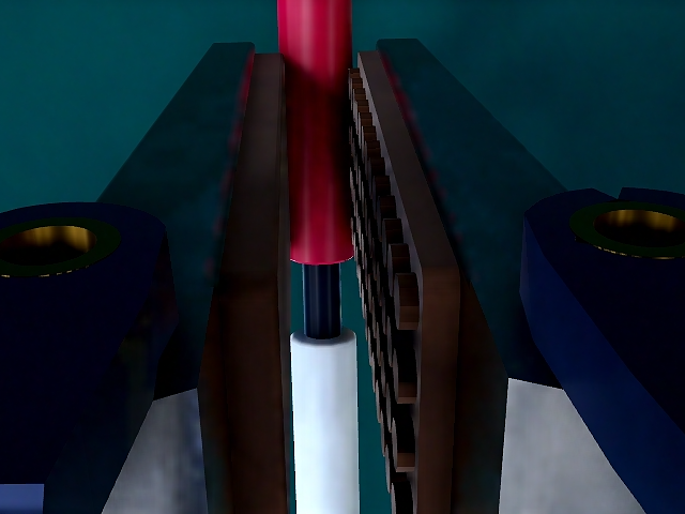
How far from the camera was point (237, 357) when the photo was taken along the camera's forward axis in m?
0.050

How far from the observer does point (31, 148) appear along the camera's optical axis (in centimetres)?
14.9

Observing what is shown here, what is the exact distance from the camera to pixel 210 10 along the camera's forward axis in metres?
0.145

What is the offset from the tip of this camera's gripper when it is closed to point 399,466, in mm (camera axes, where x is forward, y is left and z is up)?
(-44, -6, -23)

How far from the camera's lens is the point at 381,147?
71 mm

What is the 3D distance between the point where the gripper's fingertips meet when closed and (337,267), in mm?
13

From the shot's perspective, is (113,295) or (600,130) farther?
(600,130)

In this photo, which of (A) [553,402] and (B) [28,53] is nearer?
(A) [553,402]

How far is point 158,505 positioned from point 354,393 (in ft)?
0.225

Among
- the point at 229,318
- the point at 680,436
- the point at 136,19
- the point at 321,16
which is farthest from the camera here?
the point at 136,19

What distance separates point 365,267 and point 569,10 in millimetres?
87

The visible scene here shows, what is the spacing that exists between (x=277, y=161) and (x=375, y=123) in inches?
0.57

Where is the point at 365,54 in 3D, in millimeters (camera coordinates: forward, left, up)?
(94, -2, 20)

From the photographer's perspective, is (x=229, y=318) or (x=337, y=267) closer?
(x=229, y=318)

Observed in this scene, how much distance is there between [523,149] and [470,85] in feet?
0.292

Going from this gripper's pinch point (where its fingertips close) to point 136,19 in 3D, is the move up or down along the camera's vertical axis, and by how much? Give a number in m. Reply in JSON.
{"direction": "up", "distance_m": 0.026}

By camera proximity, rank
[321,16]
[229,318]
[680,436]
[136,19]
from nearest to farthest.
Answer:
1. [680,436]
2. [229,318]
3. [321,16]
4. [136,19]

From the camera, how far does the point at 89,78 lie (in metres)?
0.147

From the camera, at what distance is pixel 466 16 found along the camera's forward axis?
147mm

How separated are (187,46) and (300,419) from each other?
68 mm

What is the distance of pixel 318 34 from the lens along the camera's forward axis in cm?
9.4

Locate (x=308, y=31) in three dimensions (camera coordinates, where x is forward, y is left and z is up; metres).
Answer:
(0.094, 0.003, 0.022)

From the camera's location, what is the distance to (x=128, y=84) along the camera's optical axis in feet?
0.484

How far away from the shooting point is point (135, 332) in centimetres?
3.3

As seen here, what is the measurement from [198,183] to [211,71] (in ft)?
0.096

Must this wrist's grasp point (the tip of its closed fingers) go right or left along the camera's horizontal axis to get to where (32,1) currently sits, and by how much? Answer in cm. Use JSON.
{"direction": "left", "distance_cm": 4.5}

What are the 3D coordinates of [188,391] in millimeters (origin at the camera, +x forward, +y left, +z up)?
(37, 6, -5)
